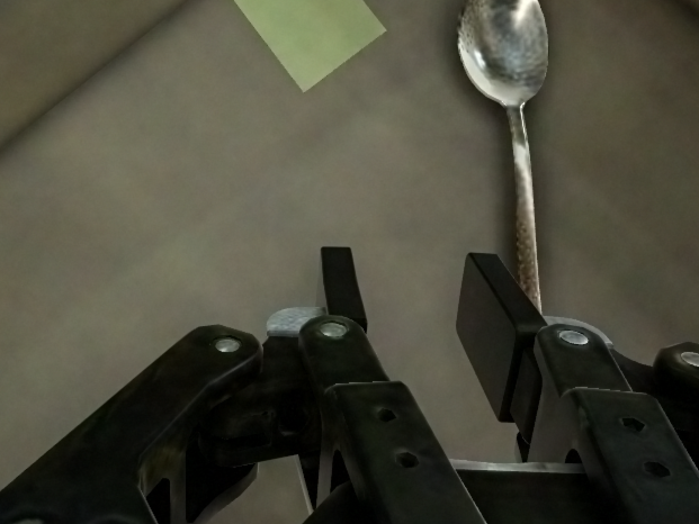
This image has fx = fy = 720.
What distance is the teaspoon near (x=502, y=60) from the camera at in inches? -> The depth is 9.8 inches.
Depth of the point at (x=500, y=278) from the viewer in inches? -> About 6.2 inches.
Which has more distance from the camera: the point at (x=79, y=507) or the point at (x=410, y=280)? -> The more distant is the point at (x=410, y=280).
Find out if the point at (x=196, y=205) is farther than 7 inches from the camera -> Yep.
